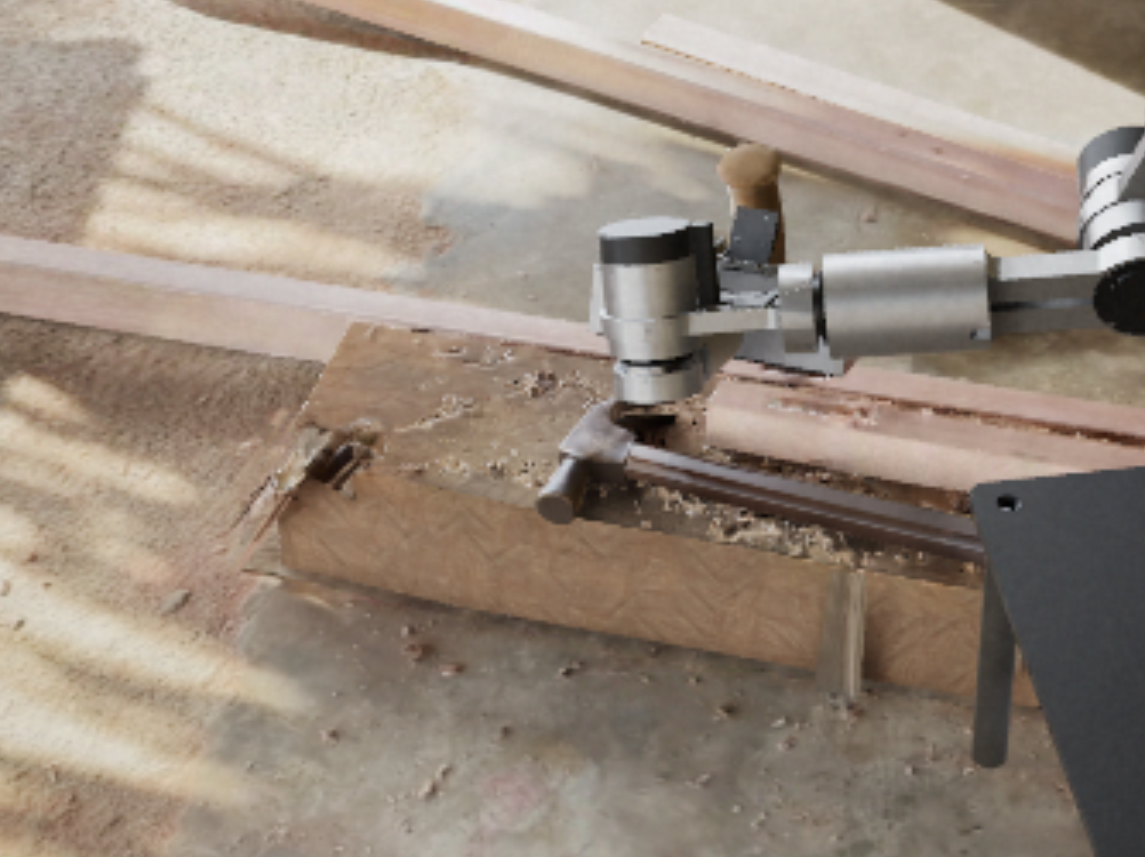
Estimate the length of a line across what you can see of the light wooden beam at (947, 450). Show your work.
Real span ≈ 4.5 cm
Opposite edges: (942, 486), (954, 415)
Span in pixels = √((954 − 942)² + (486 − 415)²) = 72 px
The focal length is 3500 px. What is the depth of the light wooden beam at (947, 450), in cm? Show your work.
Depth = focal length × real span ÷ span in pixels = 3500 × 4.5 ÷ 72 = 218.8 cm
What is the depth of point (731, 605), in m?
2.200
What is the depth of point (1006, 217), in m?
2.582
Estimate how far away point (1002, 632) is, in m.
1.866
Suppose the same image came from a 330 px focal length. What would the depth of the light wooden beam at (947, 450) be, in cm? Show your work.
Depth = focal length × real span ÷ span in pixels = 330 × 4.5 ÷ 72 = 20.6 cm
